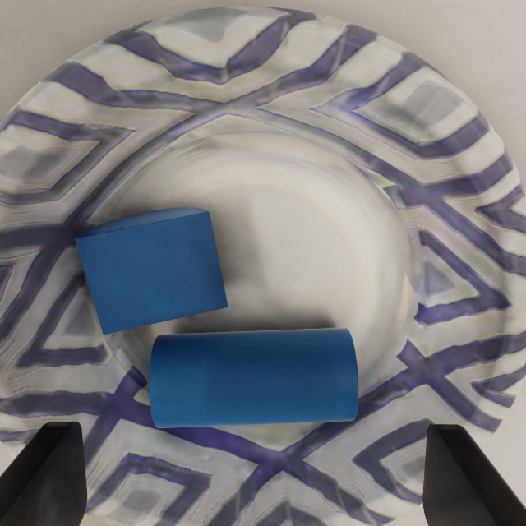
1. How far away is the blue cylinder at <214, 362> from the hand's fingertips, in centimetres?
About 3.3 centimetres
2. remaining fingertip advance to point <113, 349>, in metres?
About 0.050 metres
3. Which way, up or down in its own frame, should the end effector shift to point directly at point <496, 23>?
Up
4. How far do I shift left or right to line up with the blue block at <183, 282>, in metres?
Left: 0.020 metres
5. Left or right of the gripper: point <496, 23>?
Right
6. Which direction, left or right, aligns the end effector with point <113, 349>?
Left
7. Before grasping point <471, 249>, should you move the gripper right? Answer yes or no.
Yes
